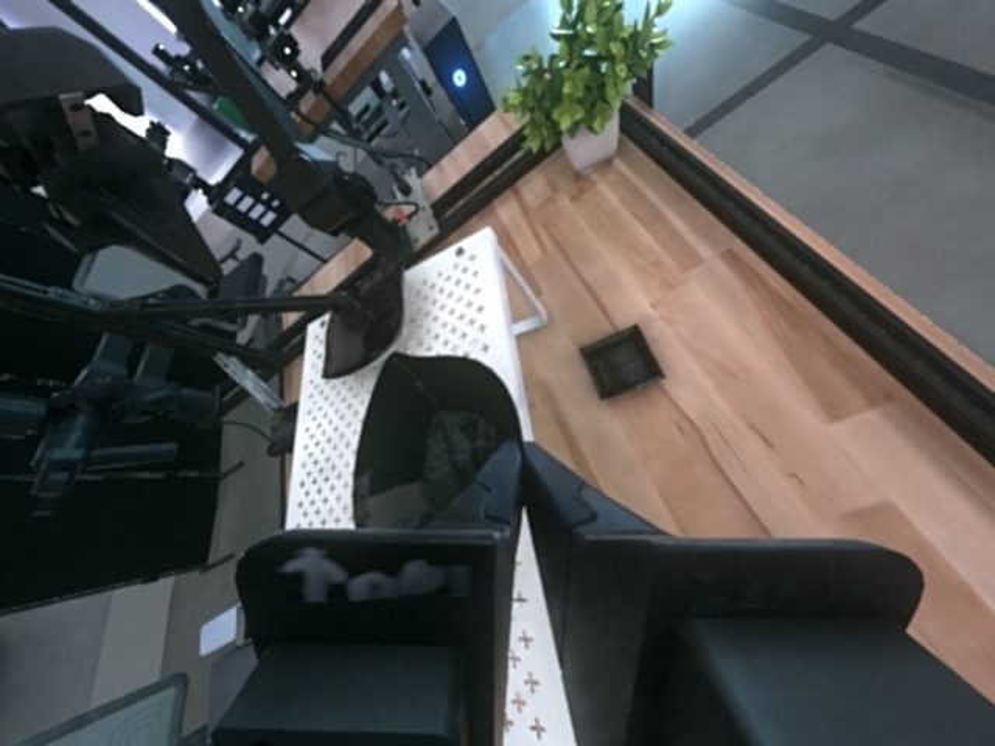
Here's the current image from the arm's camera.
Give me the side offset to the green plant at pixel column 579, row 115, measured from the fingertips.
right by 6.7 cm
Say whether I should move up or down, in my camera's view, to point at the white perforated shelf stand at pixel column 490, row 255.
up
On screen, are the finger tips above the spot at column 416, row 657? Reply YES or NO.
YES
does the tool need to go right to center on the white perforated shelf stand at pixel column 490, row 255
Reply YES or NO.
NO
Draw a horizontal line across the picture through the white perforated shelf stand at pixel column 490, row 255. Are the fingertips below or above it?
below
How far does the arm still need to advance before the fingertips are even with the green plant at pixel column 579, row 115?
approx. 22.5 cm
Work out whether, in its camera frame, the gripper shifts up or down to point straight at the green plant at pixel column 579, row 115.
up
